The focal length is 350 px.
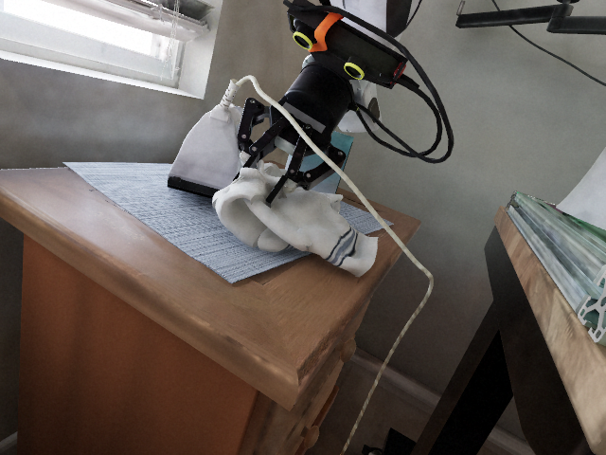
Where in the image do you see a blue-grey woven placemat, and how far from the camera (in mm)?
(178, 216), 426 mm

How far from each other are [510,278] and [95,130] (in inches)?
25.36

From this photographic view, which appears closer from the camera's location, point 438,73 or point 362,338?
point 438,73

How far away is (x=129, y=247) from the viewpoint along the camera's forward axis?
1.074 ft

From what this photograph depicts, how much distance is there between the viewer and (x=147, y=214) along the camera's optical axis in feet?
1.329

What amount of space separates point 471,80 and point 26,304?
3.514 feet

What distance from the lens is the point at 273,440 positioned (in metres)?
0.416

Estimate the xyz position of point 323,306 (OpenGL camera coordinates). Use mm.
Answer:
(19, -75, -333)

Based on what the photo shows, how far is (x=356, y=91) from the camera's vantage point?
43.8 cm

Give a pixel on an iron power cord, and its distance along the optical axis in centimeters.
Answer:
[407, 324], 50.8 centimeters

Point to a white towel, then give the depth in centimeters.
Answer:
(298, 220), 40.0 centimeters

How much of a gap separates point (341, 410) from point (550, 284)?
0.894 metres

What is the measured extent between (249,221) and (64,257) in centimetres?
18.1

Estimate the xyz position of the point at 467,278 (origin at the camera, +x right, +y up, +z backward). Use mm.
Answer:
(489, -151, -1046)

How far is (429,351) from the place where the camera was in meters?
1.136

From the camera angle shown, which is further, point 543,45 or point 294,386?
point 543,45

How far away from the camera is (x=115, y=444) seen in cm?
41.9

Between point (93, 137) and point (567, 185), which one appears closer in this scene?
point (93, 137)

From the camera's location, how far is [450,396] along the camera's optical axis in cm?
48.4

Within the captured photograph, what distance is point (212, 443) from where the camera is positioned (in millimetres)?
343
